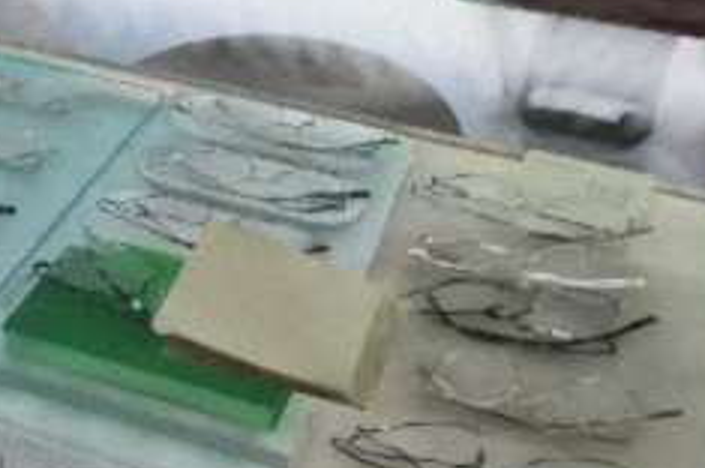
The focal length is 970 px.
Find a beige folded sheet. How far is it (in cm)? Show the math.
Location: (319, 346)
Opposite edges: (177, 281), (386, 365)
Size in pixels = sqrt((386 - 177)^2 + (365 - 281)^2) = 225 px
Physical size ≈ 5.8 cm
Depth = focal length * physical size / size in pixels = 970 * 5.8 / 225 = 25.0 cm
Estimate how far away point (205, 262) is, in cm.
26.1
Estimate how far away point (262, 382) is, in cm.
23.8
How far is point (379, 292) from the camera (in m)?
0.254
